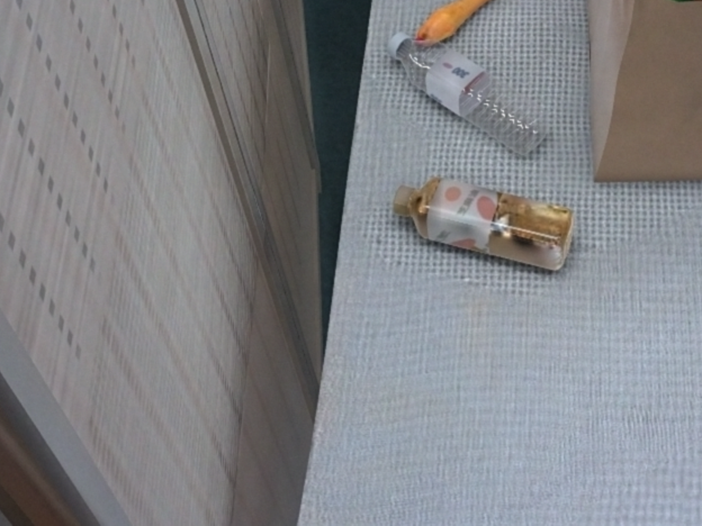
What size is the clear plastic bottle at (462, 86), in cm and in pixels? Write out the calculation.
True size ≈ 19.8 cm
Opposite edges: (399, 45), (543, 139)
Size in the image = sqrt((543 - 399)^2 + (139 - 45)^2) = 172 px
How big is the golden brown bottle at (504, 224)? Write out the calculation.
True size ≈ 17.1 cm
Opposite edges: (408, 201), (570, 241)
Size in the image = sqrt((570 - 408)^2 + (241 - 201)^2) = 167 px
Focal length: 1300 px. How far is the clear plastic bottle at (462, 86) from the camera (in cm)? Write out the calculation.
Depth = focal length * true size / size in the image = 1300 * 19.8 / 172 = 149.7 cm
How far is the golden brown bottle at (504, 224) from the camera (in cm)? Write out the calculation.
Depth = focal length * true size / size in the image = 1300 * 17.1 / 167 = 133.1 cm
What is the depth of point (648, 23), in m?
1.190
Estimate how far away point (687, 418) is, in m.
1.225
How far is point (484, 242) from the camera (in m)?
1.303
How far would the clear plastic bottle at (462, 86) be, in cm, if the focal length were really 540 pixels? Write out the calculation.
Depth = focal length * true size / size in the image = 540 * 19.8 / 172 = 62.2 cm
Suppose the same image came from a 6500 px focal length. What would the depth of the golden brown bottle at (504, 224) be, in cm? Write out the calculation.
Depth = focal length * true size / size in the image = 6500 * 17.1 / 167 = 665.6 cm
